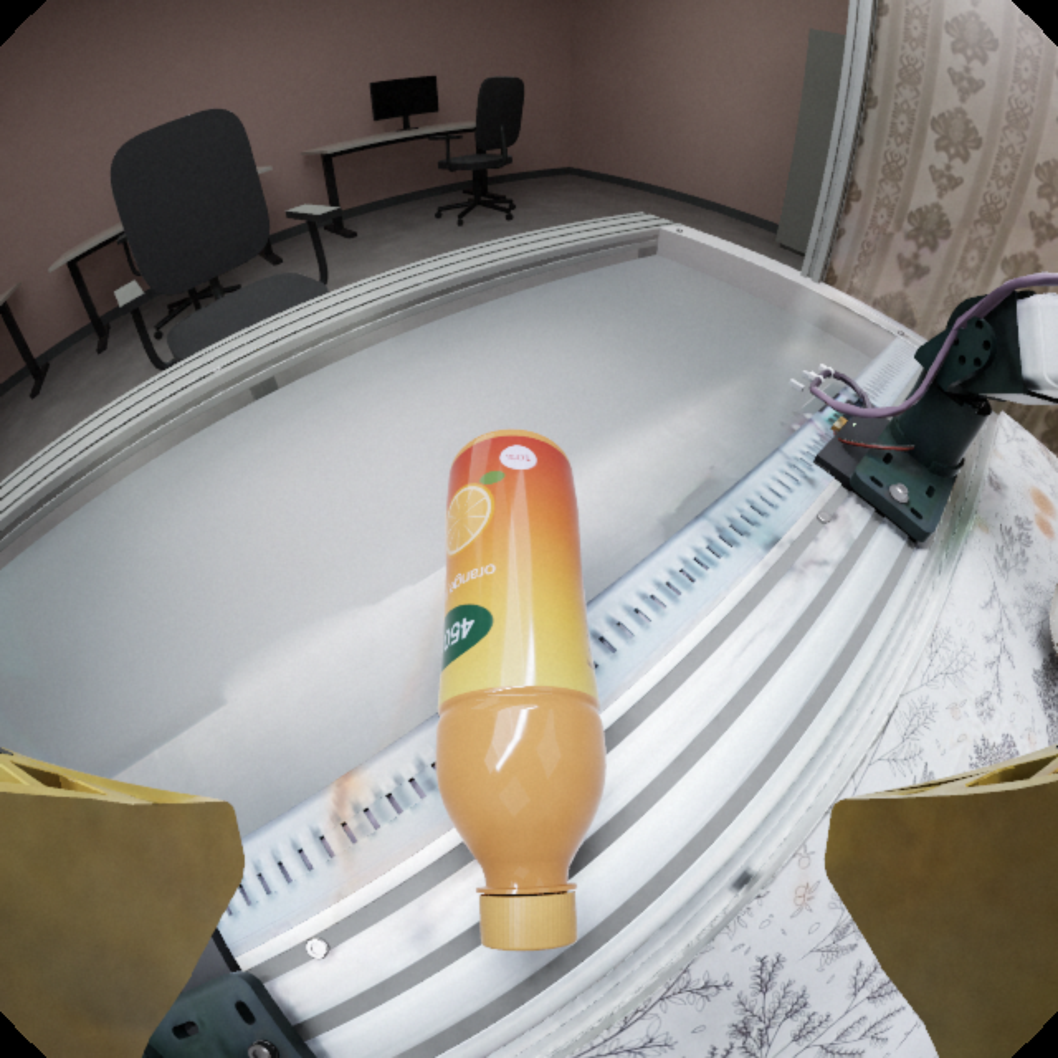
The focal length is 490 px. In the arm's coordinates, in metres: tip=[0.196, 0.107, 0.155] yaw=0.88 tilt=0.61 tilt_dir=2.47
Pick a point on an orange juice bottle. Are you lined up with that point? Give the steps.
Orange juice bottle: pixel (539, 675)
Going straight down, the gripper lands at: (537, 872)
Error right in the picture: about 0.001 m
Error up in the picture: about 0.060 m
Picture right, in the arm's axes = (cos(yaw), sin(yaw)) = (cos(0.88), sin(0.88)) = (0.637, 0.771)
Picture up, in the arm's axes = (-sin(yaw), cos(yaw)) = (-0.771, 0.637)
Move = error right * picture right + error up * picture up = 0.001 * (0.637, 0.771) + 0.060 * (-0.771, 0.637) = (-0.046, 0.039) m
Target = tip + move = (0.196, 0.107) + (-0.046, 0.039) = (0.150, 0.146) m
Length of the move = sqrt((-0.046)^2 + 0.039^2) = 0.060 m
Lined up (within 0.02 m)? 0.060 >= 0.02, so no
